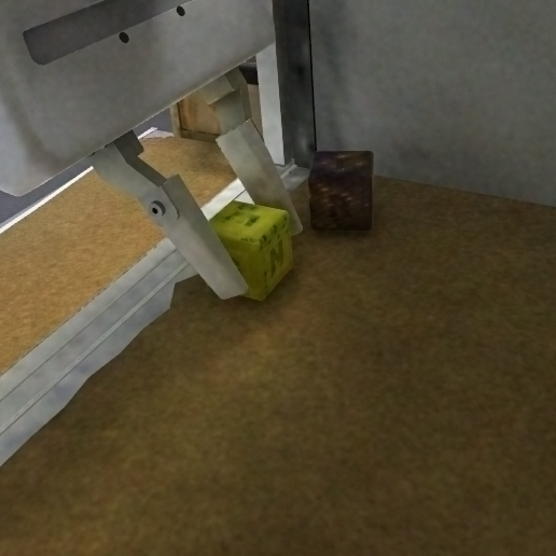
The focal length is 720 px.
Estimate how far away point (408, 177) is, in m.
0.47
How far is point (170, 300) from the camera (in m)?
0.39
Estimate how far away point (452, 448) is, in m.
0.28
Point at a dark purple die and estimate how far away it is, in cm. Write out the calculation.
Position in the image: (345, 208)
Opposite edges: (341, 150), (341, 230)
Apparent size = 230 - 150 = 80 px
Actual size ≈ 4.8 cm
Depth = focal length * actual size / apparent size = 720 * 4.8 / 80 = 43.2 cm
